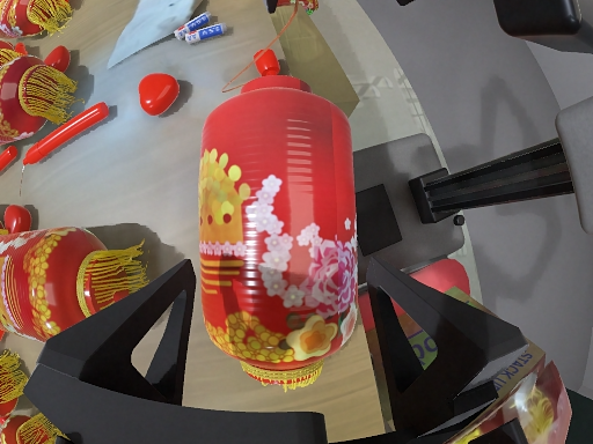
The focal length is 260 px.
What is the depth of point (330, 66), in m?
0.755
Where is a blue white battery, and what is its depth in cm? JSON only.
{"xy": [184, 29], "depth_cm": 22.0}
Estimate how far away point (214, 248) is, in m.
0.134
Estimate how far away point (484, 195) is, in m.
0.502
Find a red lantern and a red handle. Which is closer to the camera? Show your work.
Red lantern: pixel (268, 150), depth ~ 12.6 cm
Red handle: pixel (46, 146), depth ~ 19.5 cm
Depths: 12.6 < 19.5
Closer: red lantern
